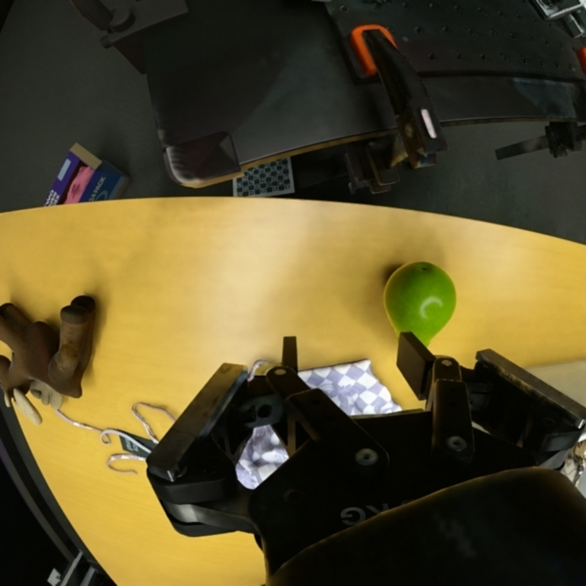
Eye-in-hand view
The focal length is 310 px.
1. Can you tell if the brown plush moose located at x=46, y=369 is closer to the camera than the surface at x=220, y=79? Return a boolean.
false
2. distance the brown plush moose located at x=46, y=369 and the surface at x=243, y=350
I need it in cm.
23.0 centimetres
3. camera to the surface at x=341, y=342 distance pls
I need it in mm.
304 millimetres
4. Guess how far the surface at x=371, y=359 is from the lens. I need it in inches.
12.2 inches
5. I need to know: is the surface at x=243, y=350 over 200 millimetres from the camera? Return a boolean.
true
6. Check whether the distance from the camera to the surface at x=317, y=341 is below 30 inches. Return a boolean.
true
